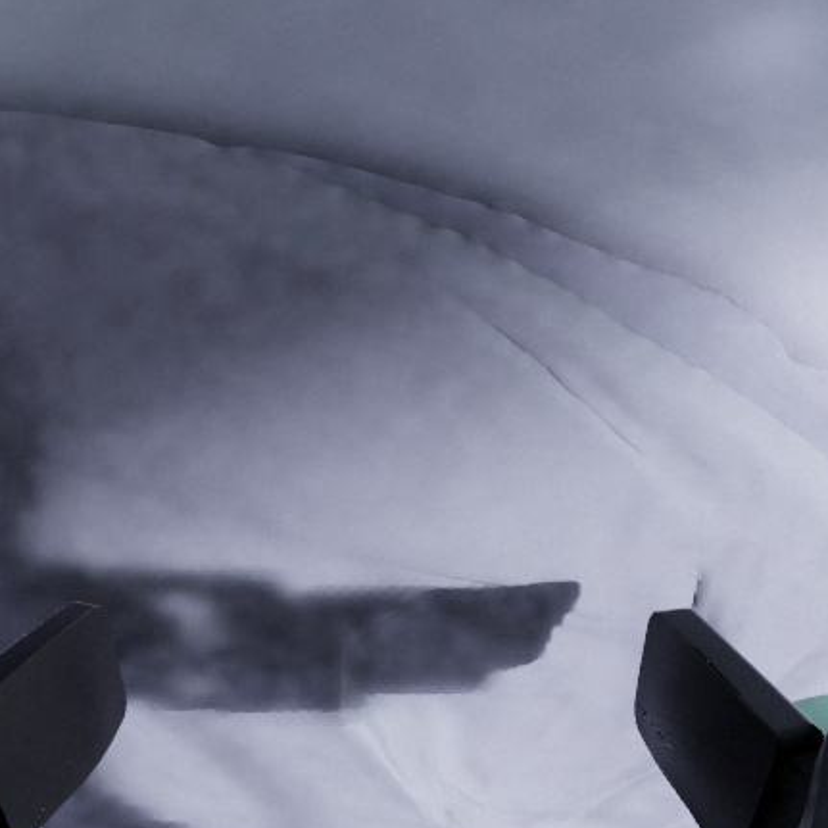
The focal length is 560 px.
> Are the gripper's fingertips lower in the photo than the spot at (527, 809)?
no
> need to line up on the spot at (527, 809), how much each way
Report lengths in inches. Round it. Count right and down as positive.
1, 3
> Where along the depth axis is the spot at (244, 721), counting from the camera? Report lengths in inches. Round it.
4
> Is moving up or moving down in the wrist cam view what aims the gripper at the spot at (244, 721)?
down
